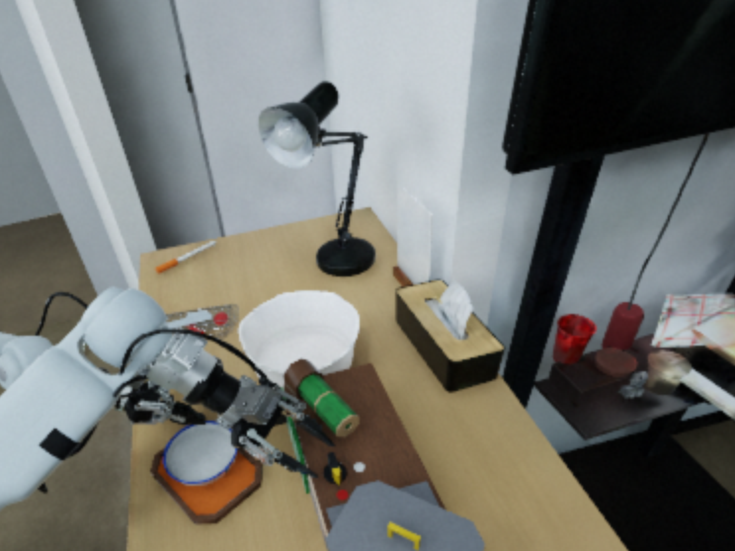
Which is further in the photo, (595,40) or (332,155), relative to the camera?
(332,155)

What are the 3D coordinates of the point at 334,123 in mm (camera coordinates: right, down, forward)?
(-121, -465, 1725)

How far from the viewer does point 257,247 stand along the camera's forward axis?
54.09 inches

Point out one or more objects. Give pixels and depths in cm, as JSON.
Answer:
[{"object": "black desk lamp", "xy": [289, 147], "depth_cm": 96.3}, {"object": "green octagonal cylinder", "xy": [338, 411], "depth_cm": 70.6}, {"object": "plate", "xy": [210, 453], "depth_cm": 80.0}, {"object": "octagonal tray", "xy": [242, 482], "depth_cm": 76.6}, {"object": "tissue box", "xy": [417, 307], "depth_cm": 101.6}]

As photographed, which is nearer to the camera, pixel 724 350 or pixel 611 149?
pixel 611 149

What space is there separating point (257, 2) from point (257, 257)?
29.41 inches

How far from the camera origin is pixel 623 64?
68.6cm

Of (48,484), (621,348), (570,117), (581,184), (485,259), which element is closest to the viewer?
(570,117)

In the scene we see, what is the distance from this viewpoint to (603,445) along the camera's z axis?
5.293ft

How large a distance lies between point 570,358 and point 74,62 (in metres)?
1.41

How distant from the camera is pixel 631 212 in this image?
3.780 feet

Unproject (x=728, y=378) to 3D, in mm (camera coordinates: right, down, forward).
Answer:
(697, 216, 1101)

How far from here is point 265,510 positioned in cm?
73.4

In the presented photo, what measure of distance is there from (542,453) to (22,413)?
0.74m

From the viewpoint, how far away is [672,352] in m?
1.17

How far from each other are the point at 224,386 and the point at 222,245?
33.45 inches

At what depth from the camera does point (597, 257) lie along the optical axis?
1194 millimetres

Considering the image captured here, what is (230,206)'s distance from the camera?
1803 mm
